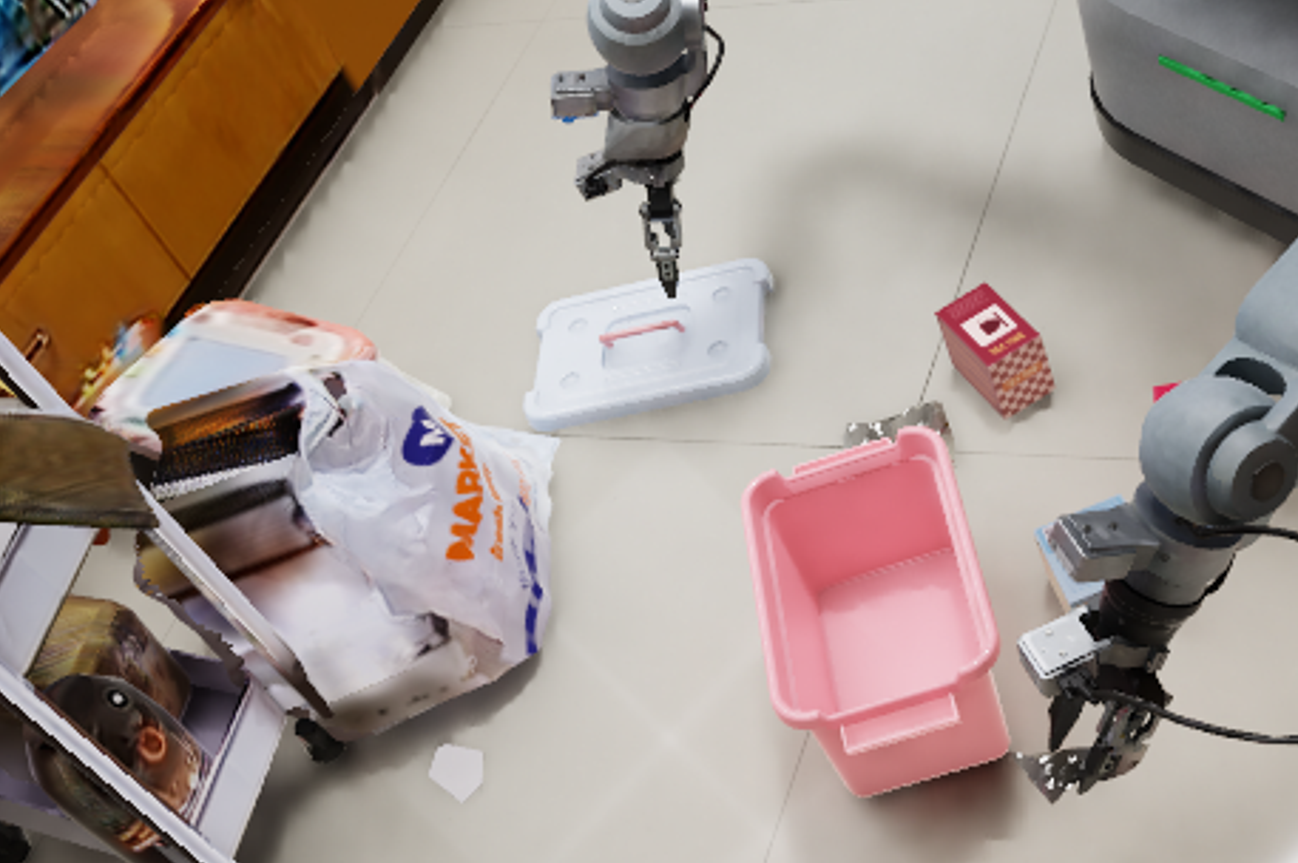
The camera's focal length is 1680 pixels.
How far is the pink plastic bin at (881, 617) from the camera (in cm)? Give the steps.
Real size ≈ 29.5 cm
Edge pixels: (827, 457), (917, 781)
Apparent size = √((917 - 827)² + (781 - 457)²) = 336 px
Distance from the camera = focal length · real size / apparent size = 1680 · 29.5 / 336 = 147.5 cm
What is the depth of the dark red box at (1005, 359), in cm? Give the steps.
Real size ≈ 13.0 cm
Edge pixels: (951, 302), (1040, 397)
Apparent size = √((1040 - 951)² + (397 - 302)²) = 130 px
Distance from the camera = focal length · real size / apparent size = 1680 · 13.0 / 130 = 168.0 cm
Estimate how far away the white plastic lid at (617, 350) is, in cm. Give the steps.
Real size ≈ 26.8 cm
Edge pixels: (537, 367), (763, 320)
Apparent size = √((763 - 537)² + (367 - 320)²) = 231 px
Distance from the camera = focal length · real size / apparent size = 1680 · 26.8 / 231 = 194.9 cm
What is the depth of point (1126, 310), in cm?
172.2
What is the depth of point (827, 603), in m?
1.58
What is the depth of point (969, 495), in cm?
162.4
